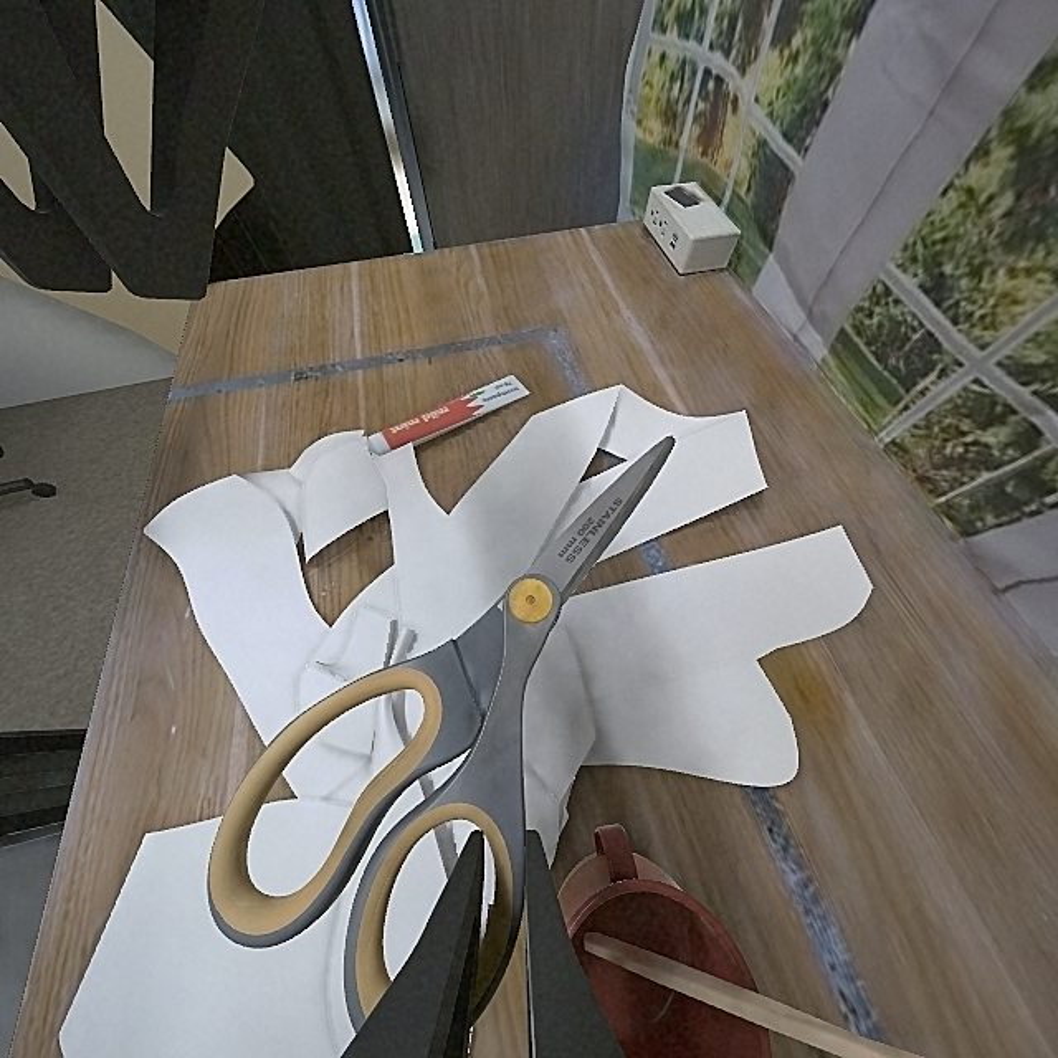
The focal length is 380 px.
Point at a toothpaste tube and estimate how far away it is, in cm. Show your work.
Position in the image: (433, 428)
Edges: (370, 450), (522, 385)
Size in the image = sqrt((522 - 370)**2 + (450 - 385)**2) = 165 px
Real size ~ 18.2 cm
Depth = focal length * real size / size in the image = 380 * 18.2 / 165 = 41.9 cm
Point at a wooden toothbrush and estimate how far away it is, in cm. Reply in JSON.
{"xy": [810, 1034], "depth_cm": 14.0}
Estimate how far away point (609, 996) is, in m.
0.217
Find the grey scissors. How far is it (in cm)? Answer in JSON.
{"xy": [491, 653], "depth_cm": 12.2}
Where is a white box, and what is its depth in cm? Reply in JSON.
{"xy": [703, 225], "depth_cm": 49.0}
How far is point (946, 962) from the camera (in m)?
0.223
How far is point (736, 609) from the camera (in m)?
0.312
